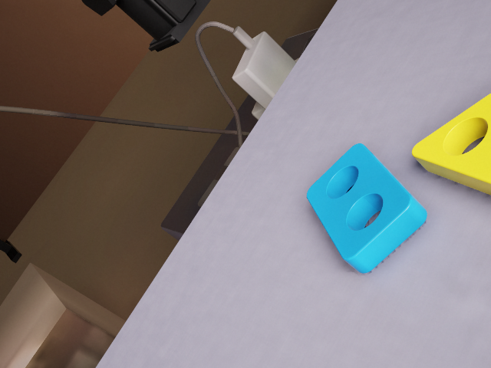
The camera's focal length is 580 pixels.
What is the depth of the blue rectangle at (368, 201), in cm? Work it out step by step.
Physical size ≈ 2.6 cm
Opposite edges: (330, 238), (395, 177)
Size in pixels = √((395 − 330)² + (238 − 177)²) = 89 px
Distance from the camera = focal length × physical size / size in pixels = 580 × 2.6 / 89 = 16.9 cm
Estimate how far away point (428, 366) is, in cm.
13.1
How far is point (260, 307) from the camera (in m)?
0.19
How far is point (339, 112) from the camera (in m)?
0.23
